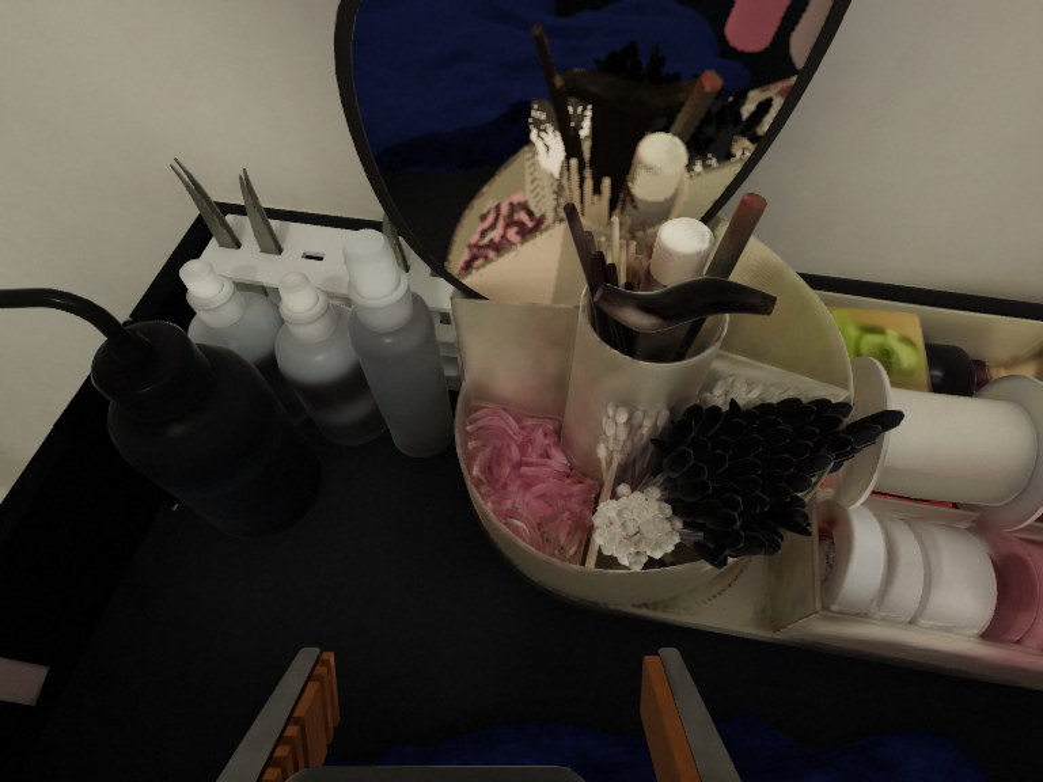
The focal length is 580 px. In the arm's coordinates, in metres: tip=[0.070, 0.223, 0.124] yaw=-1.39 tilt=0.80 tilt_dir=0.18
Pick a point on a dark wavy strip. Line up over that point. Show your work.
Dark wavy strip: at (693, 296)
Going straight down, the gripper lands at: (507, 715)
Error right in the image ≈ 0.055 m
Error up in the image ≈ 0.098 m
Image right, in the arm's axes = (cos(yaw), sin(yaw)) = (cos(-1.39), sin(-1.39)) = (0.180, -0.984)
Image up, in the arm's axes = (-sin(yaw), cos(yaw)) = (0.984, 0.180)
Move = error right * image right + error up * image up = 0.055 * (0.180, -0.984) + 0.098 * (0.984, 0.180) = (0.106, -0.036) m
New position = tip + move = (0.070, 0.223) + (0.106, -0.036) = (0.176, 0.187) m
Length of the move = sqrt(0.106^2 + (-0.036)^2) = 0.112 m
Lined up to begin with (within 0.02 m)? 0.112 >= 0.02, so no
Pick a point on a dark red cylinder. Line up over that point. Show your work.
Dark red cylinder: at (748, 215)
Going straight down, the gripper lands at: (507, 715)
Error right in the image ≈ 0.070 m
Error up in the image ≈ 0.114 m
Image right, in the arm's axes = (cos(yaw), sin(yaw)) = (cos(-1.39), sin(-1.39)) = (0.180, -0.984)
Image up, in the arm's axes = (-sin(yaw), cos(yaw)) = (0.984, 0.180)
Move = error right * image right + error up * image up = 0.070 * (0.180, -0.984) + 0.114 * (0.984, 0.180) = (0.125, -0.048) m
New position = tip + move = (0.070, 0.223) + (0.125, -0.048) = (0.195, 0.175) m
Length of the move = sqrt(0.125^2 + (-0.048)^2) = 0.134 m
Lined up to begin with (within 0.02 m)? 0.134 >= 0.02, so no
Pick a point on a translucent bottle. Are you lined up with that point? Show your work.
Translucent bottle: at (416, 414)
Going straight down, the gripper lands at: (507, 715)
Error right in the image ≈ -0.042 m
Error up in the image ≈ 0.121 m
Image right, in the arm's axes = (cos(yaw), sin(yaw)) = (cos(-1.39), sin(-1.39)) = (0.180, -0.984)
Image up, in the arm's axes = (-sin(yaw), cos(yaw)) = (0.984, 0.180)
Move = error right * image right + error up * image up = -0.042 * (0.180, -0.984) + 0.121 * (0.984, 0.180) = (0.112, 0.063) m
New position = tip + move = (0.070, 0.223) + (0.112, 0.063) = (0.182, 0.286) m
Length of the move = sqrt(0.112^2 + 0.063^2) = 0.129 m
Lined up (within 0.02 m)? 0.129 >= 0.02, so no
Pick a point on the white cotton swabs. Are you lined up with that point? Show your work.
White cotton swabs: at (626, 515)
Going straight down, the gripper lands at: (507, 715)
Error right in the image ≈ 0.040 m
Error up in the image ≈ 0.053 m
Image right, in the arm's axes = (cos(yaw), sin(yaw)) = (cos(-1.39), sin(-1.39)) = (0.180, -0.984)
Image up, in the arm's axes = (-sin(yaw), cos(yaw)) = (0.984, 0.180)
Move = error right * image right + error up * image up = 0.040 * (0.180, -0.984) + 0.053 * (0.984, 0.180) = (0.059, -0.030) m
New position = tip + move = (0.070, 0.223) + (0.059, -0.030) = (0.129, 0.193) m
Length of the move = sqrt(0.059^2 + (-0.030)^2) = 0.066 m
Lined up (within 0.02 m)? 0.066 >= 0.02, so no
